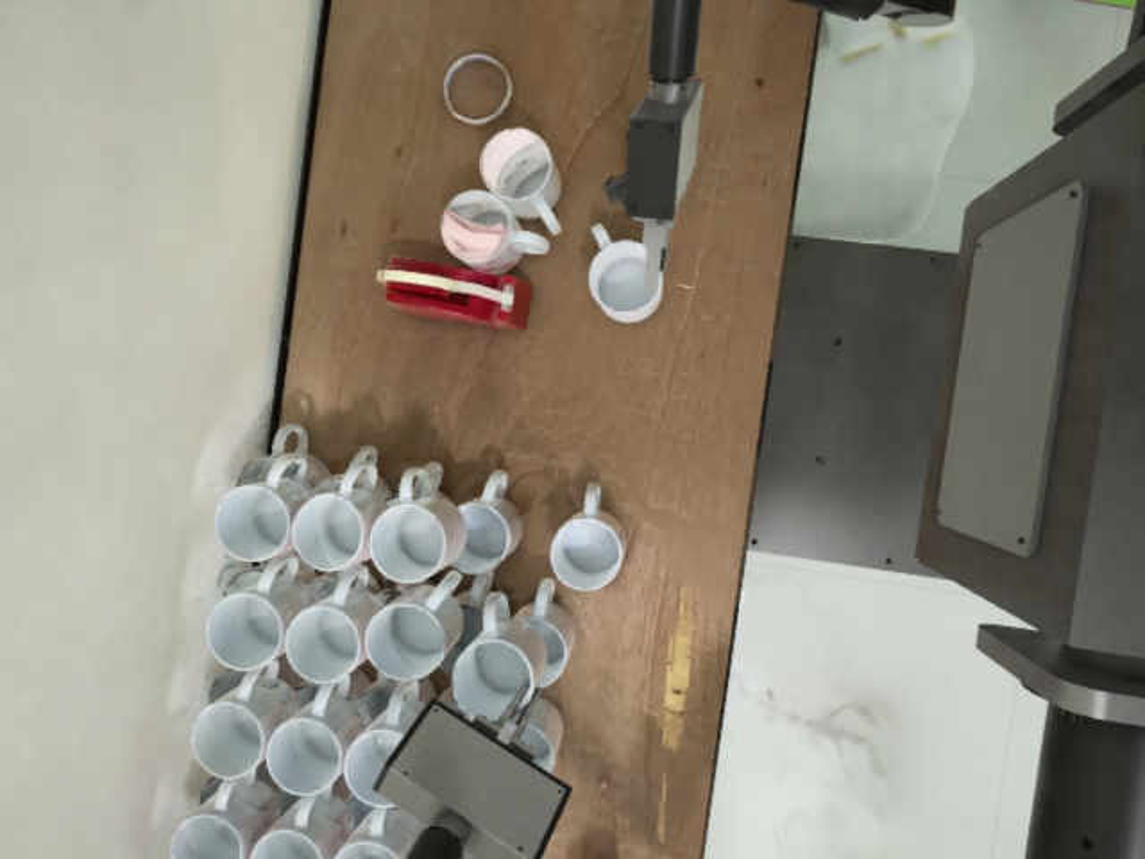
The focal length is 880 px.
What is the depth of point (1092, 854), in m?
0.513
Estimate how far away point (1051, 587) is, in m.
0.484
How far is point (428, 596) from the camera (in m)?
0.960
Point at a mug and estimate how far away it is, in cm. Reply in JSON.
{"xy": [231, 632], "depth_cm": 98.3}
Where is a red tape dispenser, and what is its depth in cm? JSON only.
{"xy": [446, 296], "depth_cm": 104.6}
